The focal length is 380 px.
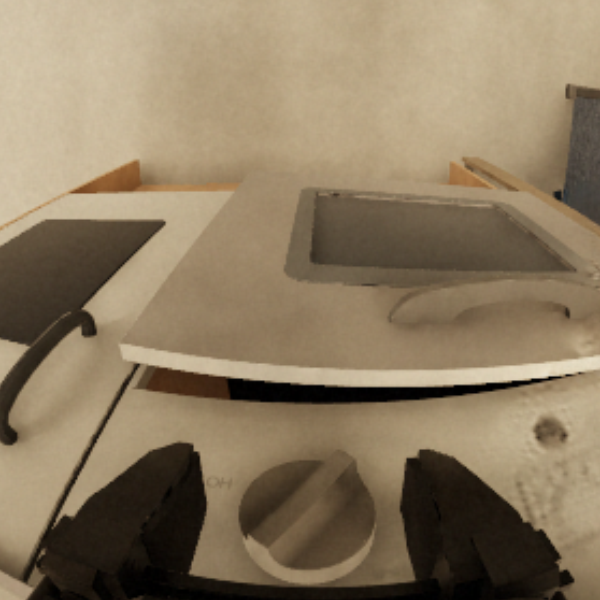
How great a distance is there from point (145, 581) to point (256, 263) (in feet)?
0.57

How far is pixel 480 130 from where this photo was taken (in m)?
0.59

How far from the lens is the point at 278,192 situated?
0.34 metres

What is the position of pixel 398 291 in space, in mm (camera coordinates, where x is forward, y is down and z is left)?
(194, -4, -51)

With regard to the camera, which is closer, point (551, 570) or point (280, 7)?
point (551, 570)

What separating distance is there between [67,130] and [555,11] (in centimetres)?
100.8

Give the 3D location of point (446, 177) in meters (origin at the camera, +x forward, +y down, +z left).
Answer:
(0.643, -0.218, -0.271)

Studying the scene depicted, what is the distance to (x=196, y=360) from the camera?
14.6cm

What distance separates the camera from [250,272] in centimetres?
20.6

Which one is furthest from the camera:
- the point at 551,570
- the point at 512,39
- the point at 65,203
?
the point at 512,39

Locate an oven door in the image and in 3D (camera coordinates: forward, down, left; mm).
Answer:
(274, 239), at (245, -39, 17)

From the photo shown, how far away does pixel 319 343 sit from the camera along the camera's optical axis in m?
0.16

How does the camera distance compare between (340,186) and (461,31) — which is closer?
(340,186)

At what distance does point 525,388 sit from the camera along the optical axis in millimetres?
150

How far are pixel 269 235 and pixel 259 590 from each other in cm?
21.7

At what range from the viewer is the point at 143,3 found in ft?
1.64

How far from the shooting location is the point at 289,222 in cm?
27.4

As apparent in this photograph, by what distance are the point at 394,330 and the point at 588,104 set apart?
0.68 metres

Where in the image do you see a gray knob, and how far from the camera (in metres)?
(287, 536), 0.089 metres
